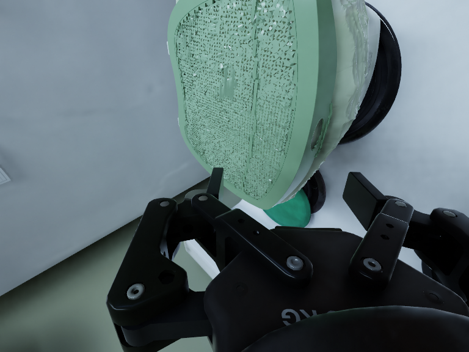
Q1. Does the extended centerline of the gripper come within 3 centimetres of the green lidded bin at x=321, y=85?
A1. No

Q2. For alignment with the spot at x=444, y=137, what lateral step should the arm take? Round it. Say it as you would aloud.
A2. Twenty-six centimetres right

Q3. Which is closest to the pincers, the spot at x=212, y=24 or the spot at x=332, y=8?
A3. The spot at x=332, y=8

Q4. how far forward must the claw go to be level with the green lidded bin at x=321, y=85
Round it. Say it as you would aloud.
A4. Six centimetres

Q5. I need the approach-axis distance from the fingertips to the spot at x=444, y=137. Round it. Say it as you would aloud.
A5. Seventeen centimetres

